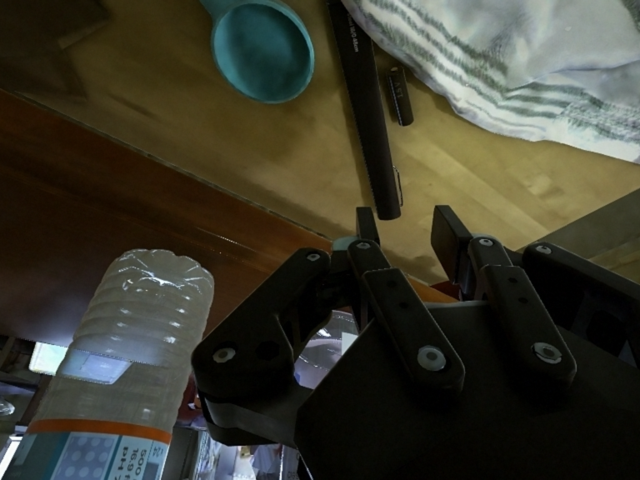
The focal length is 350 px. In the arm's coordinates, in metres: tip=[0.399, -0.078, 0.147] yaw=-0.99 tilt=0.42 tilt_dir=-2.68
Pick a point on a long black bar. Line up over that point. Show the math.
Long black bar: pixel (367, 106)
Where the gripper would land: (382, 56)
Offset right in the image ≈ -0.010 m
Offset up in the image ≈ -0.033 m
Image right, in the arm's axes = (cos(yaw), sin(yaw)) = (cos(-0.99), sin(-0.99)) = (0.549, -0.836)
Image up, in the arm's axes = (-sin(yaw), cos(yaw)) = (0.836, 0.549)
Move = offset right * image right + offset up * image up = -0.010 * (0.549, -0.836) + (-0.033) * (0.836, 0.549) = (-0.033, -0.010) m
Goal = tip + move = (0.399, -0.078) + (-0.033, -0.010) = (0.366, -0.088) m
Distance to move = sqrt((-0.033)^2 + (-0.010)^2) = 0.034 m
Already lined up (within 0.02 m)? 0.034 >= 0.02, so no
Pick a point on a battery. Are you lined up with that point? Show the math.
Battery: pixel (405, 108)
Where the gripper would land: (382, 56)
Offset right in the image ≈ 0.022 m
Offset up in the image ≈ -0.037 m
Image right, in the arm's axes = (cos(yaw), sin(yaw)) = (cos(-0.99), sin(-0.99)) = (0.549, -0.836)
Image up, in the arm's axes = (-sin(yaw), cos(yaw)) = (0.836, 0.549)
Move = offset right * image right + offset up * image up = 0.022 * (0.549, -0.836) + (-0.037) * (0.836, 0.549) = (-0.019, -0.039) m
Goal = tip + move = (0.399, -0.078) + (-0.019, -0.039) = (0.380, -0.117) m
Distance to move = sqrt((-0.019)^2 + (-0.039)^2) = 0.043 m
Lined up (within 0.02 m)? 0.043 >= 0.02, so no
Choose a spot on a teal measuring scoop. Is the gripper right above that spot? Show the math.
Teal measuring scoop: pixel (248, 49)
Where the gripper would land: (382, 56)
Offset right in the image ≈ -0.104 m
Offset up in the image ≈ 0.005 m
Image right, in the arm's axes = (cos(yaw), sin(yaw)) = (cos(-0.99), sin(-0.99)) = (0.549, -0.836)
Image up, in the arm's axes = (-sin(yaw), cos(yaw)) = (0.836, 0.549)
Move = offset right * image right + offset up * image up = -0.104 * (0.549, -0.836) + 0.005 * (0.836, 0.549) = (-0.053, 0.090) m
Goal = tip + move = (0.399, -0.078) + (-0.053, 0.090) = (0.346, 0.012) m
Distance to move = sqrt((-0.053)^2 + 0.090^2) = 0.104 m
Lined up (within 0.02 m)? 0.104 >= 0.02, so no
